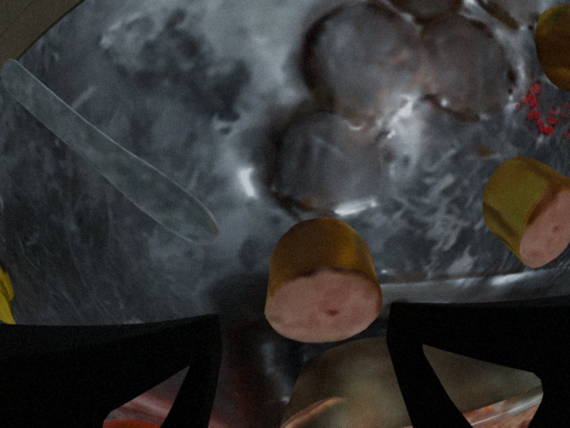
What distance separates the short food cylinder seen at [301, 287] from the small spatula seen at [143, 184]?
Answer:
7.0 cm
Could you tell me how far apart the spot at pixel [569, 217] and the spot at pixel [295, 246] really are?
Answer:
10.4 cm
Where along the depth axis is the small spatula seen at [143, 184], counting from the camera?
Answer:
10.1 cm
From the spot at pixel [186, 193], how far is the spot at pixel [525, 169]?
Answer:
12.6 cm
Guess how far the spot at pixel [569, 217] is from the lens.
Answer:
6.9 cm
For the log: distance between the spot at pixel [207, 337] and the spot at pixel [319, 328]?
Answer:
3.8 cm
Depth of the short food cylinder seen at [301, 287] from the viewer?
Answer:
8.0 cm
does the spot at pixel [319, 328] exceed 4.9 cm in distance from the camera
Answer:
yes
